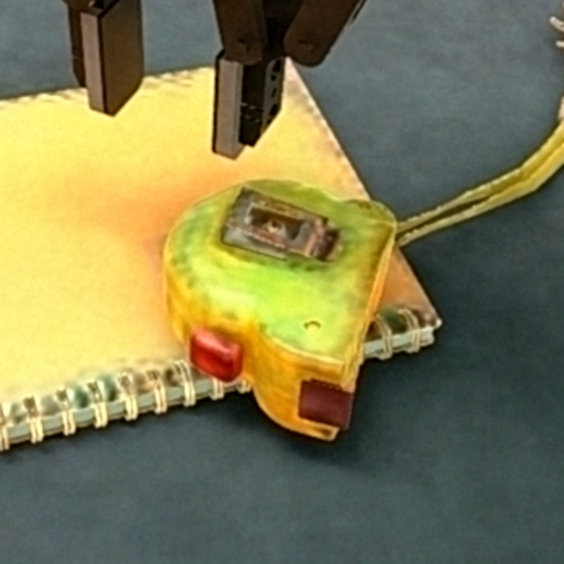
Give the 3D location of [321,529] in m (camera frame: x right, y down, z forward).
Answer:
(0.011, 0.070, 0.383)

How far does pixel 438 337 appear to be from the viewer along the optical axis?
43.4 centimetres

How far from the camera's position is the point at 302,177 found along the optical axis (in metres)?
0.468

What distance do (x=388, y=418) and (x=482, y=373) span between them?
0.120ft

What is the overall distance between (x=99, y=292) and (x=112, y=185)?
5.0 centimetres

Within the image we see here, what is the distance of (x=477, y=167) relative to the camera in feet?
1.616

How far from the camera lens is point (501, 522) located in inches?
15.26

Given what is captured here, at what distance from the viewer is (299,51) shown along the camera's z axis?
341mm

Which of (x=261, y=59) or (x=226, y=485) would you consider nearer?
(x=261, y=59)

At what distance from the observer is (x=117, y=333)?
41.4cm

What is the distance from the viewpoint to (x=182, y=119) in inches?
19.11

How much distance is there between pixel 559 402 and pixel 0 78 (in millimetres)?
245

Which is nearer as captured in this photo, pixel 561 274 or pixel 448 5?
pixel 561 274

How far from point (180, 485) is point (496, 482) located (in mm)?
93

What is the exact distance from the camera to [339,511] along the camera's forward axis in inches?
15.24

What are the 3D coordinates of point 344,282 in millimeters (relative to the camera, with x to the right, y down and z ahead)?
(18, 0, 386)

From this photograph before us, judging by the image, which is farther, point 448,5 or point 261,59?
point 448,5
